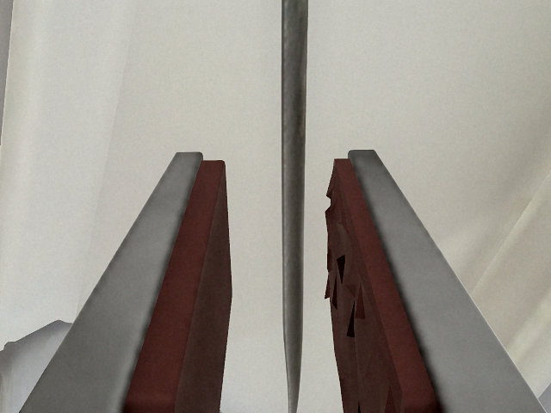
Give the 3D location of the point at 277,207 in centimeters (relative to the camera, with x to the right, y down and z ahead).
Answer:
(0.0, 0.0, 10.6)

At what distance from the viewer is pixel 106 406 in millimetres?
33

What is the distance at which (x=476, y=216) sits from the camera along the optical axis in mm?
96

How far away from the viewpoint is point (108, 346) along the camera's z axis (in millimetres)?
37

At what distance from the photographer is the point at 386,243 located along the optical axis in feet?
0.163

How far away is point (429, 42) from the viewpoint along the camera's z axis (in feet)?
0.284

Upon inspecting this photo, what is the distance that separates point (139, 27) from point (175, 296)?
69 mm

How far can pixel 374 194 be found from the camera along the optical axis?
0.194 feet

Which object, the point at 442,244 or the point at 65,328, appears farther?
the point at 65,328

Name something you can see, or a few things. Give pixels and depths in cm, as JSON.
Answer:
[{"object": "steel dental probe", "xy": [294, 334], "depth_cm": 11.1}]

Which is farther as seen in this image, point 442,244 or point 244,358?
point 244,358

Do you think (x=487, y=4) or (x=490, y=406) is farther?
(x=487, y=4)

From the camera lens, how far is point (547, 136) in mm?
88

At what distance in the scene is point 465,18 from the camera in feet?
0.276

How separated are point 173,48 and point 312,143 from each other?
0.097 ft

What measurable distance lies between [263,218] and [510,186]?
45 mm

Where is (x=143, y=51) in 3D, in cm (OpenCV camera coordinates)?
(-2.4, -2.8, 9.9)

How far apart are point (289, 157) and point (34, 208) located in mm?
52
